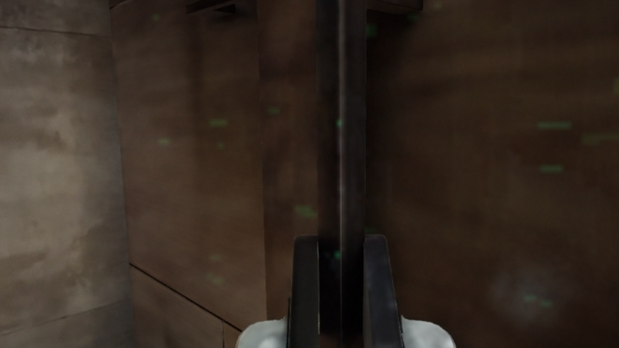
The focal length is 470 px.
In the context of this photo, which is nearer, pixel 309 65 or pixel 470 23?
pixel 470 23

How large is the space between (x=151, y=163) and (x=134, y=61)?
0.461 feet

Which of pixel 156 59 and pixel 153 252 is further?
pixel 153 252

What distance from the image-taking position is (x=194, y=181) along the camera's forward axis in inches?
22.06

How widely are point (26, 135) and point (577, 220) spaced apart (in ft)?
2.588

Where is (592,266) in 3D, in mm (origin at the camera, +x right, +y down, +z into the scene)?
(66, 22, 108)

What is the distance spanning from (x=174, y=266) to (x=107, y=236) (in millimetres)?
259

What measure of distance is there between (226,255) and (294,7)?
0.388m

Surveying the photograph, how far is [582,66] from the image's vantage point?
0.106 meters

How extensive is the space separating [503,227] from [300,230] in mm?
85

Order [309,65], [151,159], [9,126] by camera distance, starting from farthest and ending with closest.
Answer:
1. [9,126]
2. [151,159]
3. [309,65]

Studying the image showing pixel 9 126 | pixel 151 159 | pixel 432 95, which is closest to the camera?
pixel 432 95

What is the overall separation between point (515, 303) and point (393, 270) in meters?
0.041

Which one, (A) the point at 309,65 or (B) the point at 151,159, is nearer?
(A) the point at 309,65

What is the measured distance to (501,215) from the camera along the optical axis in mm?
124

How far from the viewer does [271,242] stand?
0.204 meters

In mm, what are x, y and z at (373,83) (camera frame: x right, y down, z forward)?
(21, -29, 152)

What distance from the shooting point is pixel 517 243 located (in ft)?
0.397

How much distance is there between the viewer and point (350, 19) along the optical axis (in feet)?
0.382

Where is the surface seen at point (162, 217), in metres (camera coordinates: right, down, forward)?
(-0.197, 0.058, 0.639)

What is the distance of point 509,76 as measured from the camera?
0.118 meters

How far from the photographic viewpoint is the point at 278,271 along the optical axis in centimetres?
20.2

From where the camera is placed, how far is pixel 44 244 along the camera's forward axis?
0.760 m
